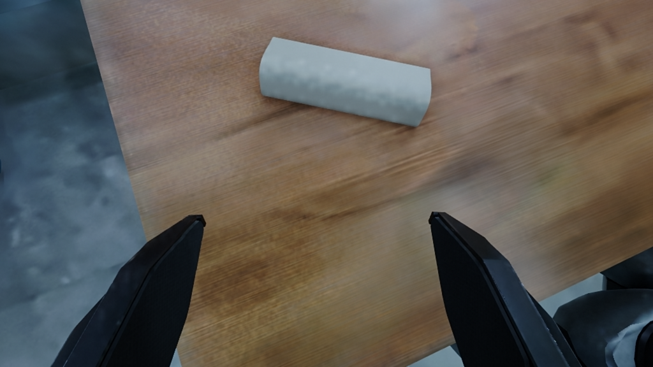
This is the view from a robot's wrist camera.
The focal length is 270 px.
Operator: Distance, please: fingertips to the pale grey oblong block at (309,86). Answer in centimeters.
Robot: 19.6 centimetres
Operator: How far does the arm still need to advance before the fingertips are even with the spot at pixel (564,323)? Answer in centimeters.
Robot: 5.9 centimetres
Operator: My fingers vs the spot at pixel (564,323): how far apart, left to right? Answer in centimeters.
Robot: 28.1 centimetres right
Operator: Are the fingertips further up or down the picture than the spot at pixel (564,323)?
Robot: up
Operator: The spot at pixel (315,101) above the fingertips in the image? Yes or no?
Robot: yes
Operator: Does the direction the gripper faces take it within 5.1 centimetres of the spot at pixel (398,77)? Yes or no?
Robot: no
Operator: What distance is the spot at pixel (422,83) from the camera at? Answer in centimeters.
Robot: 26.6 centimetres
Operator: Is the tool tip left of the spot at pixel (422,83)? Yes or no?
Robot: yes
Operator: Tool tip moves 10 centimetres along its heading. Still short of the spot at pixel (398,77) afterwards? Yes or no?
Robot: yes
